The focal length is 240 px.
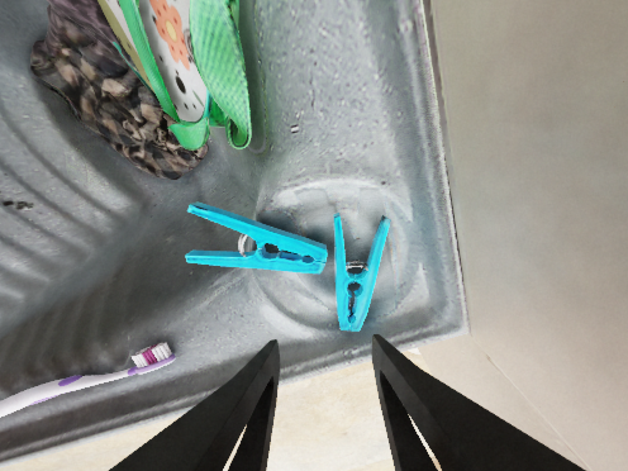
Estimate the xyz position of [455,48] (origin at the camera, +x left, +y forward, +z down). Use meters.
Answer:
(-0.056, 0.096, -0.071)

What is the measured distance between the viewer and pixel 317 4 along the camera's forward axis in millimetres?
130

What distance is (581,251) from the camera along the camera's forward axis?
0.208ft

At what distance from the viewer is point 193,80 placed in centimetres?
19.2

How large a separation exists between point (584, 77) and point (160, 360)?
0.817 feet

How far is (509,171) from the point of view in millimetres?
84

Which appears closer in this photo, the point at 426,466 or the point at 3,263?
the point at 426,466

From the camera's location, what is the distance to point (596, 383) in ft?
0.22

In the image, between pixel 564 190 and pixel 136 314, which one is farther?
pixel 136 314

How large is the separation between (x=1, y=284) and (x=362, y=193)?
1.183 ft

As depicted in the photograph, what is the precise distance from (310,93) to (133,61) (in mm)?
193

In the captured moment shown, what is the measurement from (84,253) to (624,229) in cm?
40.5

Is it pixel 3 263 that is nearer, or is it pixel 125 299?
pixel 125 299

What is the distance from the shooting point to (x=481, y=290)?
0.411 ft

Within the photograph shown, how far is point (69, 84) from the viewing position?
0.29 m

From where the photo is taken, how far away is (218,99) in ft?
0.55

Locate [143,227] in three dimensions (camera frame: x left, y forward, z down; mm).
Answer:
(190, 291, -4)

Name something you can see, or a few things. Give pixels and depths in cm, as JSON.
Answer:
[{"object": "blue clothes peg", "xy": [365, 294], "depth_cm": 15.8}]
